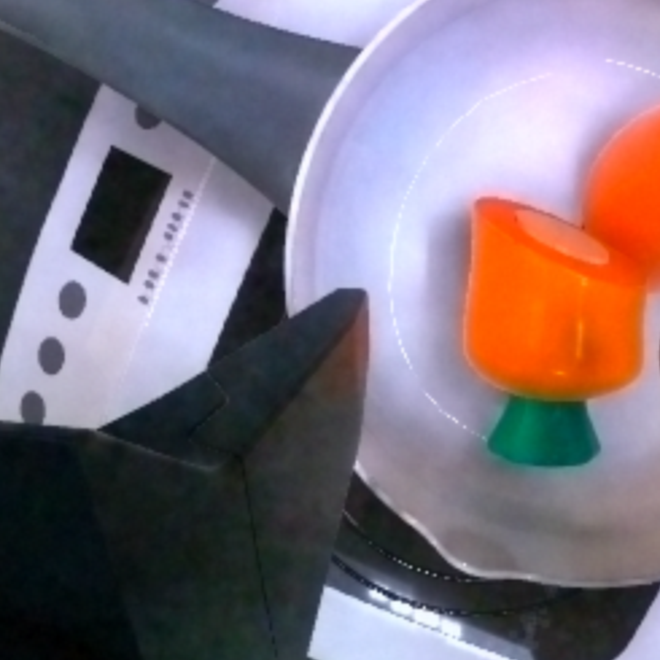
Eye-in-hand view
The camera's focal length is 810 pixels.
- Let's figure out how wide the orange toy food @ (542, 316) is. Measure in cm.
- 3.2 cm
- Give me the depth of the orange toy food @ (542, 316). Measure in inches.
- 5.3 in
